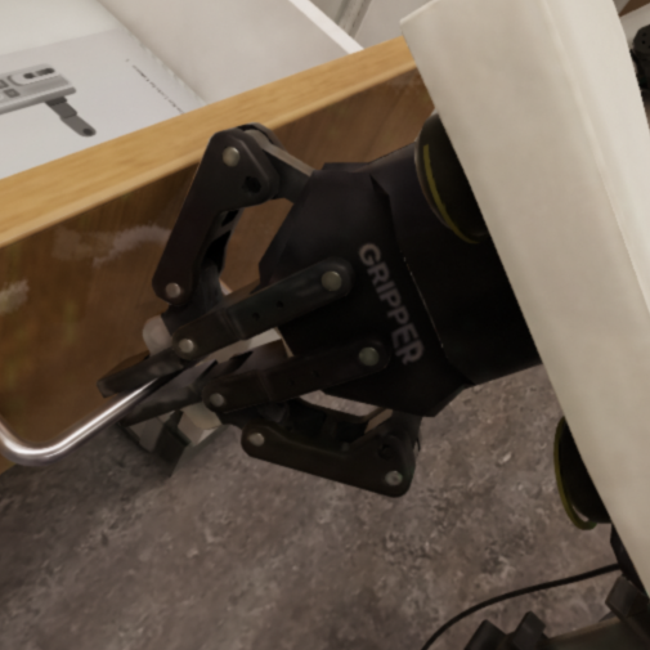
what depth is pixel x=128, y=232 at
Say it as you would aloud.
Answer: Eight inches.
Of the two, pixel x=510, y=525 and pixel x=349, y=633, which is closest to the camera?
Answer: Pixel x=349, y=633.
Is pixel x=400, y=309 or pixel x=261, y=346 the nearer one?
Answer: Pixel x=400, y=309.
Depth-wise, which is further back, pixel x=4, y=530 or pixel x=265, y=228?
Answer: Pixel x=4, y=530.
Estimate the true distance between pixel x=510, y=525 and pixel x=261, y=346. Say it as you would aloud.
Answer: Forty-four inches.
